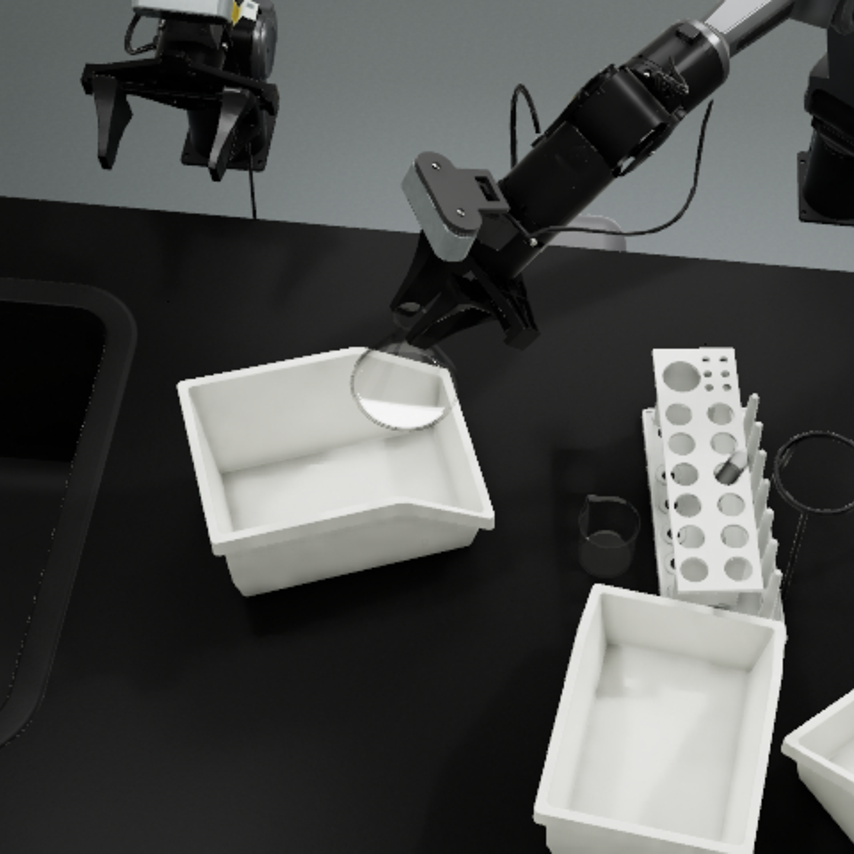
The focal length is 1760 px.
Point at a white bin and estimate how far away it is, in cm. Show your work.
Pixel: (618, 751)
Opposite edges: (557, 714), (768, 757)
Span in pixels = √((768 − 557)² + (757 − 714)²) = 215 px
Physical span ≈ 15.6 cm
Distance = focal length × physical span / span in pixels = 1760 × 15.6 / 215 = 127.7 cm
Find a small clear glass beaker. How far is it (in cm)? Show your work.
Pixel: (602, 516)
Opposite edges: (609, 496), (609, 578)
Span in pixels = 578 − 496 = 82 px
Physical span ≈ 6.9 cm
Distance = focal length × physical span / span in pixels = 1760 × 6.9 / 82 = 148.1 cm
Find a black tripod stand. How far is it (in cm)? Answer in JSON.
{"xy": [787, 497], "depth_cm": 140.0}
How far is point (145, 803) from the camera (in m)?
1.330
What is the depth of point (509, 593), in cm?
146.4
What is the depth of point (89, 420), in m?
1.516
